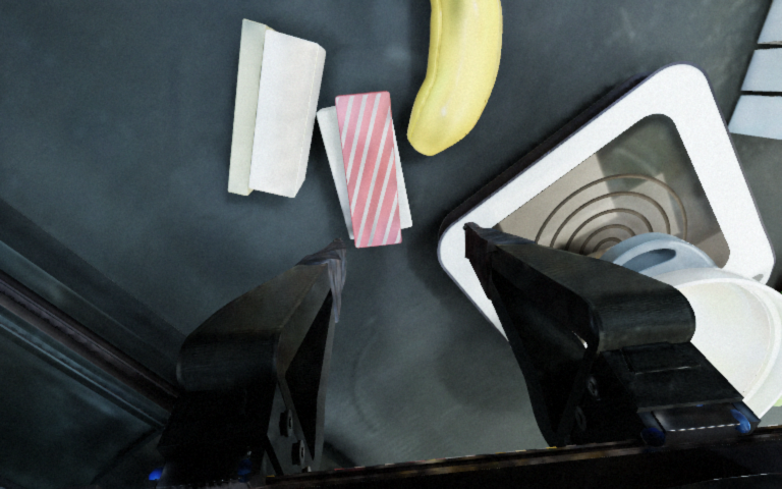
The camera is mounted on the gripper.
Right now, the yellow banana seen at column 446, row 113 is 6.8cm from the gripper tips.
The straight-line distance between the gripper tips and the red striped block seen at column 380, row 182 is 4.6cm.
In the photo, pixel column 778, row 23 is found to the right of the gripper.
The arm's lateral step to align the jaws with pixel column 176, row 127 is 11.5cm to the left.
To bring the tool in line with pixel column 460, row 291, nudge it right.
